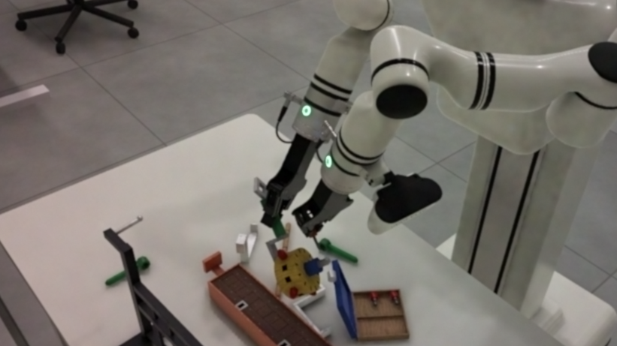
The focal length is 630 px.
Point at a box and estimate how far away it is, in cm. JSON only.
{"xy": [359, 322], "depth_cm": 103.2}
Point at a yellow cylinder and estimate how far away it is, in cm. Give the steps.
Position in the image: (301, 263)
Endpoints: (290, 251), (307, 294)
Size in pixels = √((307 - 290)² + (294 - 251)²) = 46 px
Physical size ≈ 6.6 cm
Depth = focal length · physical size / size in pixels = 630 · 6.6 / 46 = 90.4 cm
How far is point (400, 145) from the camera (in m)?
2.685
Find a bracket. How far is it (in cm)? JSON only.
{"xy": [244, 251], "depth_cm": 108.4}
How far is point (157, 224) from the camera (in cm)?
119.2
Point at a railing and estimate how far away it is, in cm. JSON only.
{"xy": [186, 339], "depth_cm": 82.7}
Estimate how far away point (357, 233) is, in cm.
119.6
